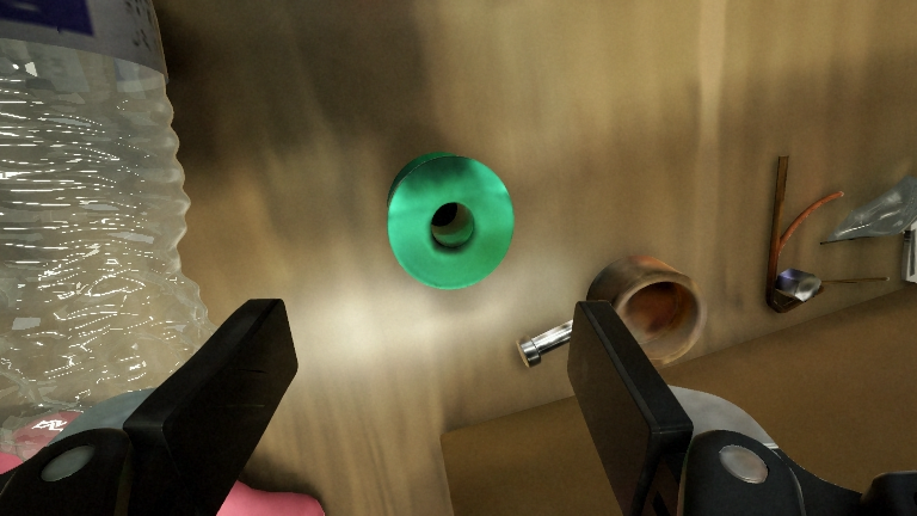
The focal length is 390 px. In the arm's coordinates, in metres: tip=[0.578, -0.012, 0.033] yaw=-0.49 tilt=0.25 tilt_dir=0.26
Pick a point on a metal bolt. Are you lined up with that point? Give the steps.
Metal bolt: at (530, 355)
Spot straight below the gripper: (417, 263)
Error right in the image ≈ 0.057 m
Error up in the image ≈ -0.057 m
Image right, in the arm's axes = (cos(yaw), sin(yaw)) = (cos(-0.49), sin(-0.49)) = (0.882, -0.471)
Image up, in the arm's axes = (-sin(yaw), cos(yaw)) = (0.471, 0.882)
Move = error right * image right + error up * image up = 0.057 * (0.882, -0.471) + (-0.057) * (0.471, 0.882) = (0.023, -0.077) m
New position = tip + move = (0.578, -0.012) + (0.023, -0.077) = (0.601, -0.089) m
Distance to move = sqrt(0.023^2 + (-0.077)^2) = 0.080 m
Lined up (within 0.02 m)? 0.080 >= 0.02, so no
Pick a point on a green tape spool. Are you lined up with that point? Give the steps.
Green tape spool: at (468, 186)
Spot straight below the gripper: (417, 263)
Error right in the image ≈ 0.019 m
Error up in the image ≈ 0.027 m
Image right, in the arm's axes = (cos(yaw), sin(yaw)) = (cos(-0.49), sin(-0.49)) = (0.882, -0.471)
Image up, in the arm's axes = (-sin(yaw), cos(yaw)) = (0.471, 0.882)
Move = error right * image right + error up * image up = 0.019 * (0.882, -0.471) + 0.027 * (0.471, 0.882) = (0.029, 0.015) m
New position = tip + move = (0.578, -0.012) + (0.029, 0.015) = (0.607, 0.003) m
Distance to move = sqrt(0.029^2 + 0.015^2) = 0.033 m
Lined up (within 0.02 m)? 0.033 >= 0.02, so no
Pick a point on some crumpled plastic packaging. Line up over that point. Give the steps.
Crumpled plastic packaging: at (881, 212)
Spot straight below the gripper: (417, 263)
Error right in the image ≈ 0.257 m
Error up in the image ≈ 0.008 m
Image right, in the arm's axes = (cos(yaw), sin(yaw)) = (cos(-0.49), sin(-0.49)) = (0.882, -0.471)
Image up, in the arm's axes = (-sin(yaw), cos(yaw)) = (0.471, 0.882)
Move = error right * image right + error up * image up = 0.257 * (0.882, -0.471) + 0.008 * (0.471, 0.882) = (0.230, -0.114) m
New position = tip + move = (0.578, -0.012) + (0.230, -0.114) = (0.808, -0.126) m
Distance to move = sqrt(0.230^2 + (-0.114)^2) = 0.257 m
Already lined up (within 0.02 m)? 0.257 >= 0.02, so no
